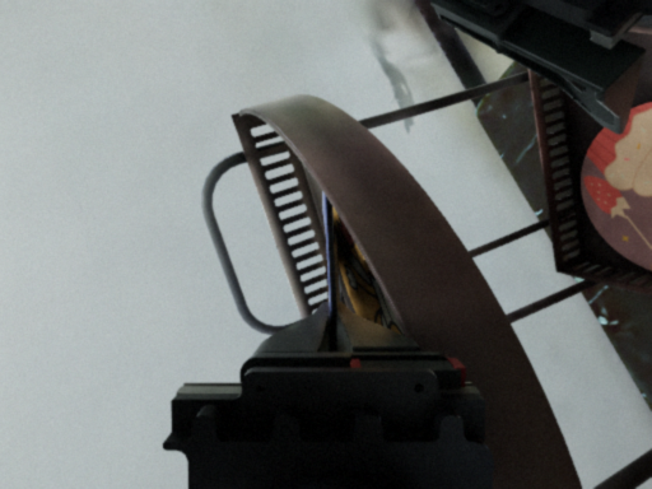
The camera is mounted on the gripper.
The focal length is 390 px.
(1) Tell me the distance from the viewpoint to the dark brown rack at (424, 268). Reply in plain English.
Solution: Around 156 millimeters.
(2) distance from camera to point (79, 361)? Reply in plain English.
Solution: That's 931 millimeters.
(3) Is point (247, 38) nearer the camera than the blue round mat at (327, 208) is?
Solution: No.
